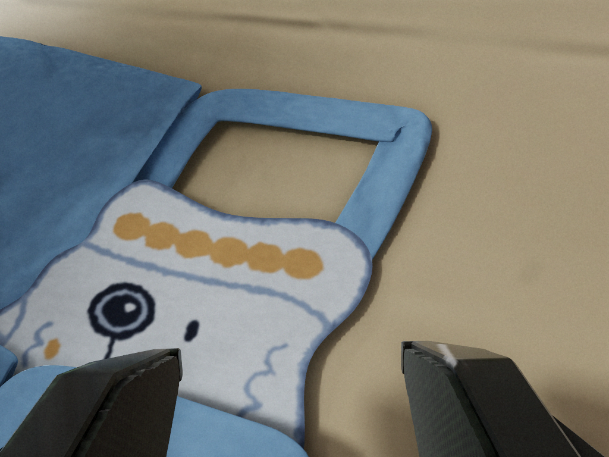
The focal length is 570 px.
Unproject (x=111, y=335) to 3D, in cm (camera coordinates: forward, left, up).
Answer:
(14.9, 5.0, -2.8)

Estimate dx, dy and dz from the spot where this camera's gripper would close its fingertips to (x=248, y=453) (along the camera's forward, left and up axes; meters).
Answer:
(0.020, 0.010, -0.024)

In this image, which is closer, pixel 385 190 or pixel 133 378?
pixel 133 378

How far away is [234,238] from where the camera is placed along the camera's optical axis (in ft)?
0.526

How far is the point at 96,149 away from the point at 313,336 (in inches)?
3.91

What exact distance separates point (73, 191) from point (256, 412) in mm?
94

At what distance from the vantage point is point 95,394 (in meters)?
0.063

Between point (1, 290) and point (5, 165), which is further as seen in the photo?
point (5, 165)

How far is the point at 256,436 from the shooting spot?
0.396 ft

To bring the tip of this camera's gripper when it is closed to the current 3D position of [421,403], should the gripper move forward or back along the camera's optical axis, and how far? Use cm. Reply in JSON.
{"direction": "back", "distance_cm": 1.7}

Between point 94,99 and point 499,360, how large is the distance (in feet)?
0.586

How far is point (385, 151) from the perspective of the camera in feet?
0.568

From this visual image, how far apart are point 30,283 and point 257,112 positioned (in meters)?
0.088

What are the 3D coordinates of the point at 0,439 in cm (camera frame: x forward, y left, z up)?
(13.5, 7.2, -5.0)

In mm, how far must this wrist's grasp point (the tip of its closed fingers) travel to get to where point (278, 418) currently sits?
41

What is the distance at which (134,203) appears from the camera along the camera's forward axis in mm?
171

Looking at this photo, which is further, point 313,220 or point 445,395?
point 313,220

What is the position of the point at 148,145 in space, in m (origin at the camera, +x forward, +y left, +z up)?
(0.186, 0.051, 0.027)

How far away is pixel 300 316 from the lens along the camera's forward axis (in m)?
0.146

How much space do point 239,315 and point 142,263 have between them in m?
0.033

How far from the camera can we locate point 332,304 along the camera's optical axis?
148 millimetres

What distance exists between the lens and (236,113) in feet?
0.629

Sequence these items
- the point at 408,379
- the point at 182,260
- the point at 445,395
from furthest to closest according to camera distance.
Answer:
the point at 182,260, the point at 408,379, the point at 445,395

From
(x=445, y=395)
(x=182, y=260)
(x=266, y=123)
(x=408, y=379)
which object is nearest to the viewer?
(x=445, y=395)

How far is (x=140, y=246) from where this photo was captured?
0.163 m

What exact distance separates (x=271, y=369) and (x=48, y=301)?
67mm

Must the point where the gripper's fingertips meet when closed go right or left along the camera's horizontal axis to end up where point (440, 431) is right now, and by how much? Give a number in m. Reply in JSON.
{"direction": "right", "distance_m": 0.019}
